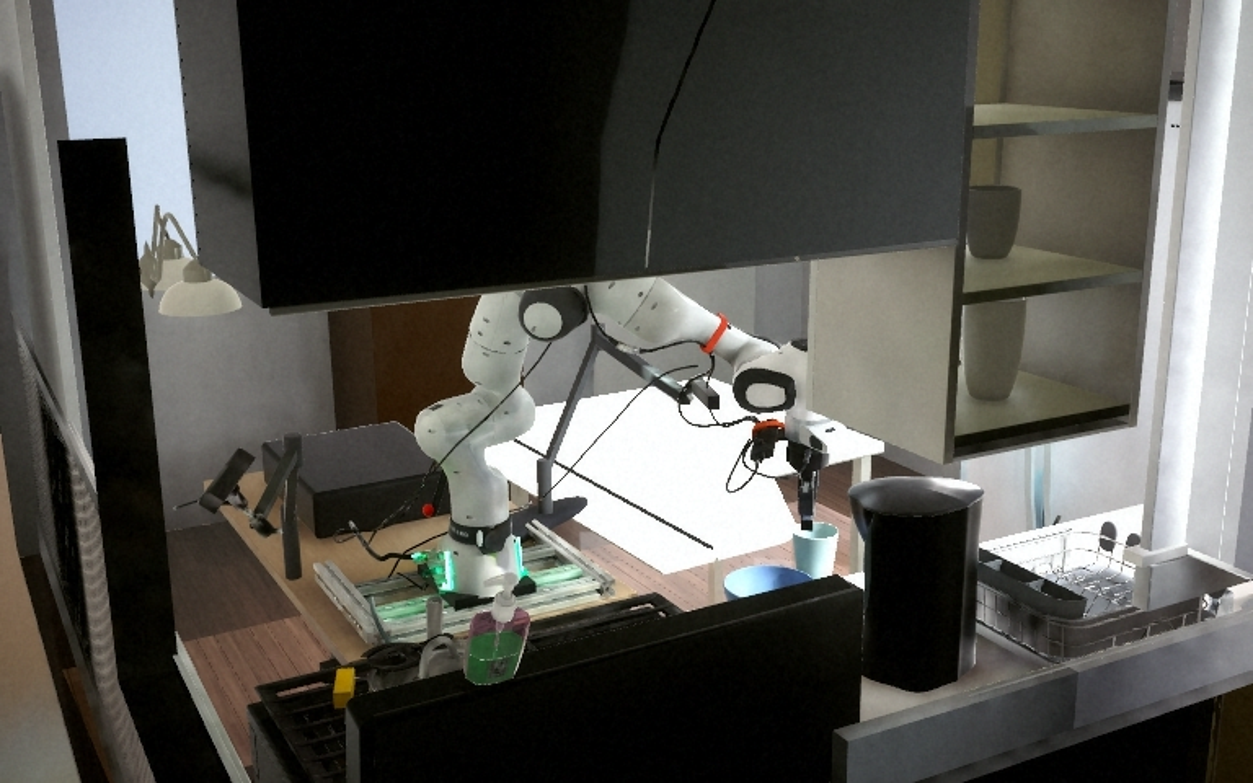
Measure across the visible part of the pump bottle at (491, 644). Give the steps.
Actual size ≈ 7.4 cm
Edge pixels: (466, 639), (523, 651)
Size in pixels = √((523 − 466)² + (651 − 639)²) = 58 px
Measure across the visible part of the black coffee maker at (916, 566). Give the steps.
Actual size ≈ 35.0 cm
Edge pixels: (916, 478), (916, 693)
Size in pixels = 693 − 478 = 215 px
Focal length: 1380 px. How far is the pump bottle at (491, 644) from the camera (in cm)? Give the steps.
Distance = focal length × actual size / size in pixels = 1380 × 7.4 / 58 = 176.1 cm
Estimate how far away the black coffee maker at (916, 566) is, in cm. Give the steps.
Distance = focal length × actual size / size in pixels = 1380 × 35.0 / 215 = 224.7 cm
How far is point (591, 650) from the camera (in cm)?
179.8
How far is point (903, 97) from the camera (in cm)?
171.7
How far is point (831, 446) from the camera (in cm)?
239.2
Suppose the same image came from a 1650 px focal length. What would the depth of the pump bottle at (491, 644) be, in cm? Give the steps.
Distance = focal length × actual size / size in pixels = 1650 × 7.4 / 58 = 210.5 cm
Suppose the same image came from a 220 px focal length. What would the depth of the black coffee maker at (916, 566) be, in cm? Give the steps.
Distance = focal length × actual size / size in pixels = 220 × 35.0 / 215 = 35.8 cm
